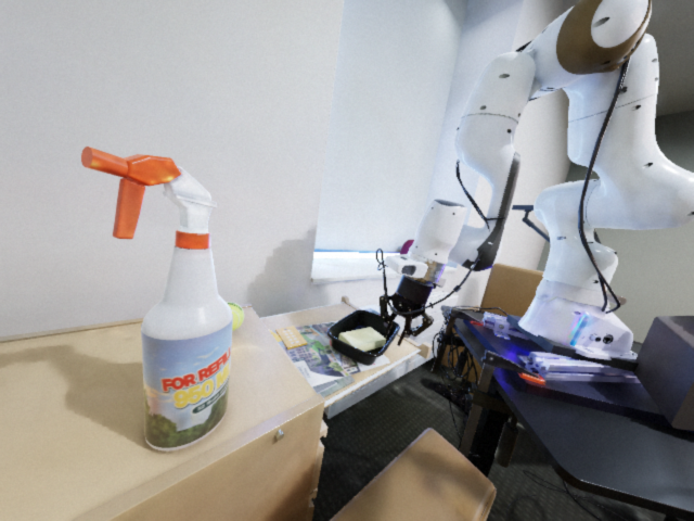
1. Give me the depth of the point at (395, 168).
149.2cm.
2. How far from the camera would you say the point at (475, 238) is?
46.6cm.
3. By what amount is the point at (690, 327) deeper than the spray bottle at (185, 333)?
18.3cm.
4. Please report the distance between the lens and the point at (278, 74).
59.7cm.
